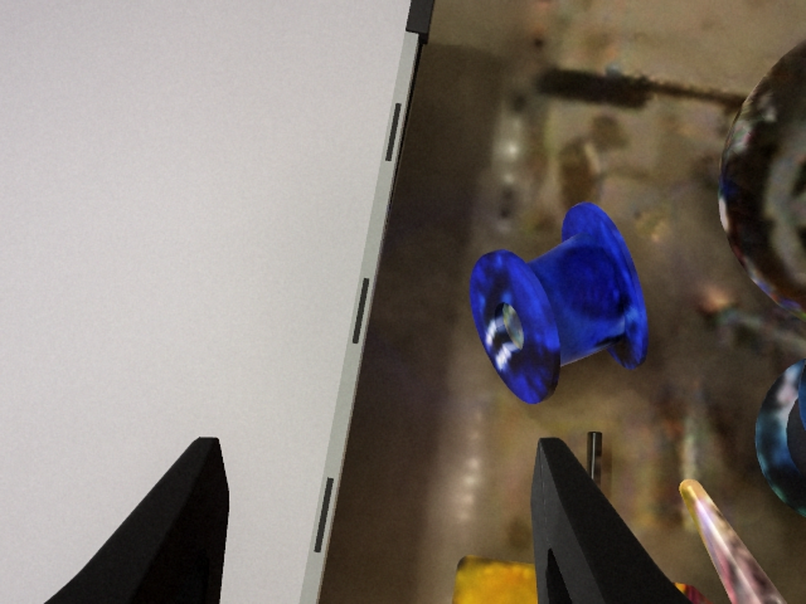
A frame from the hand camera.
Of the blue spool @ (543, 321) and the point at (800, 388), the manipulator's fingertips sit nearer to the blue spool @ (543, 321).
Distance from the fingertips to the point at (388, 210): 4.1 inches.
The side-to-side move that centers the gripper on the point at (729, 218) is 3.9 inches to the right.
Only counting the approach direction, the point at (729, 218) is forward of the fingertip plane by 5.1 inches.
